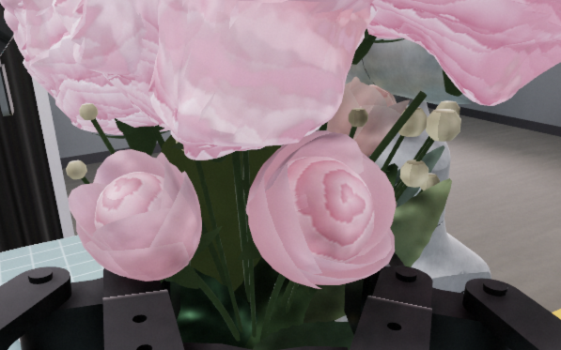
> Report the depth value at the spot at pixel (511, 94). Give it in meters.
0.092 m
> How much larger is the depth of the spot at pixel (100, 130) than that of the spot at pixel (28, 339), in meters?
0.022 m
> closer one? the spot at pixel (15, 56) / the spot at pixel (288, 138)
The spot at pixel (288, 138)
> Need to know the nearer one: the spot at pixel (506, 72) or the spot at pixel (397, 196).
The spot at pixel (506, 72)
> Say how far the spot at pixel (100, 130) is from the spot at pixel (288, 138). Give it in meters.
0.075 m
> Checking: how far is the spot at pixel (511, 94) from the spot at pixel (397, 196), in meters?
0.061 m
